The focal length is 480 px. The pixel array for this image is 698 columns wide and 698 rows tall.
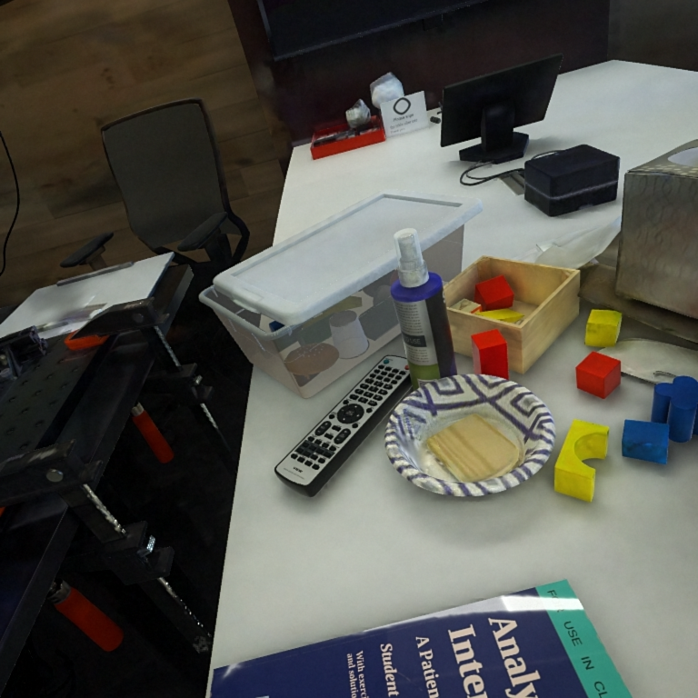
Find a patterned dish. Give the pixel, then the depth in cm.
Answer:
(488, 403), 48.7 cm

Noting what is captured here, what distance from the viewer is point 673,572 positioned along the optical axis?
336mm

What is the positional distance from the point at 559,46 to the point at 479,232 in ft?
4.430

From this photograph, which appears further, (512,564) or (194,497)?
(194,497)

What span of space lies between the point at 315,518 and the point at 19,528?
22.9 cm

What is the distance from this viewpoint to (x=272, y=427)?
565mm

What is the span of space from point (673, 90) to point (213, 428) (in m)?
1.447

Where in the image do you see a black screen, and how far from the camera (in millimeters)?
(501, 92), 1084 millimeters

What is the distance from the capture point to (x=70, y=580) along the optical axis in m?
1.402

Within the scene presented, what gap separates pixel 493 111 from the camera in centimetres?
111.4

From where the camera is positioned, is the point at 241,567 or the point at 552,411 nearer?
the point at 241,567

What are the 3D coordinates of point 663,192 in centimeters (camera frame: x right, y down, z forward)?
(28.2, -14.0, 43.3)

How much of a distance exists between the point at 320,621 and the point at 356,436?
0.566ft

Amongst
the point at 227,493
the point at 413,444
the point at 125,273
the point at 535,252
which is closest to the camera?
the point at 413,444

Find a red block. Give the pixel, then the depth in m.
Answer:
(599, 379), 0.464 m

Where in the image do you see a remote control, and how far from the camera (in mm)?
(373, 399), 526 mm

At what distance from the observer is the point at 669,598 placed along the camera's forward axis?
0.324 metres

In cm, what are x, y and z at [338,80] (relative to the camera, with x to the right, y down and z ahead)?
(-3.8, -98.4, 177.4)

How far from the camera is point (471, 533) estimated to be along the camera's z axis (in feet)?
1.300

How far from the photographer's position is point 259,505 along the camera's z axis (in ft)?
1.558

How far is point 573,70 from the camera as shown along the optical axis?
1781mm
